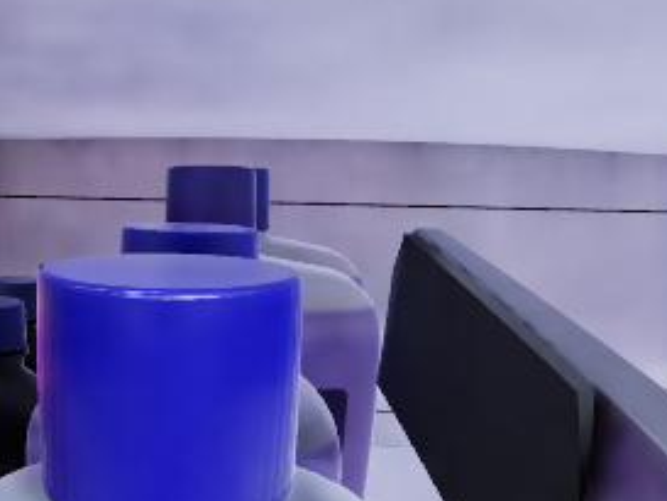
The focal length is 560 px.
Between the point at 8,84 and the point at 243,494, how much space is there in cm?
22.9

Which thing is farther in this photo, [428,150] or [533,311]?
[428,150]

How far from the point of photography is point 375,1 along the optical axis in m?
0.132

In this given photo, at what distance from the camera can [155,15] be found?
13.8 cm

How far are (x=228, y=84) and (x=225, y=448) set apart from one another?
20.7 centimetres

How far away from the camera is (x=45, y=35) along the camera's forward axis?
14.6cm

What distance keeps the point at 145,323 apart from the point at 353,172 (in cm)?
46.3

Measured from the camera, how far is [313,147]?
50.6cm

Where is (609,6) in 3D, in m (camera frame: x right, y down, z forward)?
(0.075, -0.059, 0.125)

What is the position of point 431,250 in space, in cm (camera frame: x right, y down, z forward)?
(1.2, 0.0, 7.1)

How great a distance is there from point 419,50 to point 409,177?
1.115 ft

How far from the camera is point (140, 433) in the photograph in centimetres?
5.9

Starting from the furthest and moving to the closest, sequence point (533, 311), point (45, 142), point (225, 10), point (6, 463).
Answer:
point (45, 142)
point (6, 463)
point (225, 10)
point (533, 311)

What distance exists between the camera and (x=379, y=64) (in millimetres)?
204

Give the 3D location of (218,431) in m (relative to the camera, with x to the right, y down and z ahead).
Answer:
(-0.013, 0.021, 0.063)

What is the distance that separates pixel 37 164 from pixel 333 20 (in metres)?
0.438

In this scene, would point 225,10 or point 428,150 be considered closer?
point 225,10

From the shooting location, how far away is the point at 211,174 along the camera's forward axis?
0.693 feet

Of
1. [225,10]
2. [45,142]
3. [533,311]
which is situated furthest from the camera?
[45,142]

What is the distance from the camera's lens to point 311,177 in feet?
1.669

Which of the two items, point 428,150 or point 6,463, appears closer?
point 6,463

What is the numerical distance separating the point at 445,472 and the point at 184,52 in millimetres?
165

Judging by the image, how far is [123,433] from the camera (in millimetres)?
59
